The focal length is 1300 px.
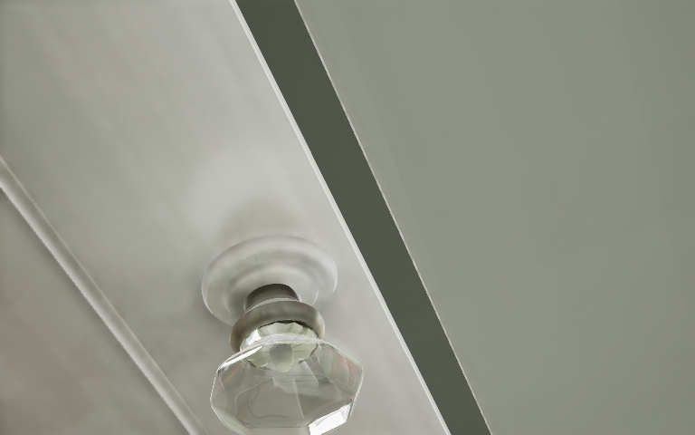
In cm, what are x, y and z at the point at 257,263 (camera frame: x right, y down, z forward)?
(-3.4, 1.7, 49.7)

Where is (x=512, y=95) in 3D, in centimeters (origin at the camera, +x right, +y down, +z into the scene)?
(3.3, -2.4, 25.7)

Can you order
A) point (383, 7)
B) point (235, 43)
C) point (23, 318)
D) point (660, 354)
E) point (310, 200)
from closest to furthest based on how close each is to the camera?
point (383, 7)
point (660, 354)
point (235, 43)
point (310, 200)
point (23, 318)

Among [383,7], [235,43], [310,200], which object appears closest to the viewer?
[383,7]

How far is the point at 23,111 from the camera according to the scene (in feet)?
1.429

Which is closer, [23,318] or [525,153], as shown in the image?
[525,153]

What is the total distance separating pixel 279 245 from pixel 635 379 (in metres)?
0.195

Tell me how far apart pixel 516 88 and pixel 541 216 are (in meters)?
0.038

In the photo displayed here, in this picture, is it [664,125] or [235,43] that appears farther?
[235,43]

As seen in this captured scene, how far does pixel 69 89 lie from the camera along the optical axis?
43.2 centimetres

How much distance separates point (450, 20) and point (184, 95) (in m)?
0.215

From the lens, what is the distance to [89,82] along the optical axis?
43.2cm

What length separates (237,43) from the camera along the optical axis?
0.431 metres

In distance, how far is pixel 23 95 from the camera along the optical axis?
0.431 metres

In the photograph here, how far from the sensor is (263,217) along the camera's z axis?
49.0 cm

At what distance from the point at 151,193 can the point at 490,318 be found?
199 millimetres

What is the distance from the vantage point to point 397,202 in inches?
10.76

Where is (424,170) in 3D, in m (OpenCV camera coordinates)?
(0.016, -0.010, 0.268)

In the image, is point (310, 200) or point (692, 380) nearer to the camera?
point (692, 380)

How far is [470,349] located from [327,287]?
0.207 metres

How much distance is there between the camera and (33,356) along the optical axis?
54.1 centimetres

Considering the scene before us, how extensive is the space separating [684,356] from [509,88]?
4.24 inches

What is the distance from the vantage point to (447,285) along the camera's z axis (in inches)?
11.59
